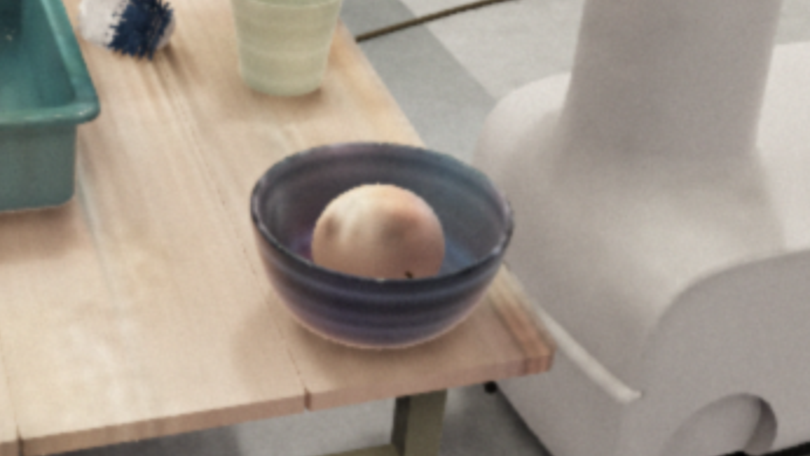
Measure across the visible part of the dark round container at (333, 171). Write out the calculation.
Real span ≈ 13.7 cm
Opposite edges: (255, 244), (509, 244)
Apparent span = 509 - 255 = 254 px
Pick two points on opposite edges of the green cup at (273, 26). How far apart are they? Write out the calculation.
Real span ≈ 7.0 cm
Opposite edges: (234, 26), (334, 26)
Apparent span = 334 - 234 = 100 px
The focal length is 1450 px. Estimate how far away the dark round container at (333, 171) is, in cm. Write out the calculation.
Depth = focal length · real span / apparent span = 1450 · 13.7 / 254 = 78.2 cm
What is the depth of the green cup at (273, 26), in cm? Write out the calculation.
Depth = focal length · real span / apparent span = 1450 · 7.0 / 100 = 101.5 cm
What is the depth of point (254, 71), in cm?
103.8
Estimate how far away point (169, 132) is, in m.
0.987
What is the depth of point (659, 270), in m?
1.231
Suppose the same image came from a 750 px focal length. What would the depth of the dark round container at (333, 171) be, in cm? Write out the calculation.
Depth = focal length · real span / apparent span = 750 · 13.7 / 254 = 40.5 cm
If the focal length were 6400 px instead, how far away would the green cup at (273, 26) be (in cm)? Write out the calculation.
Depth = focal length · real span / apparent span = 6400 · 7.0 / 100 = 448.0 cm
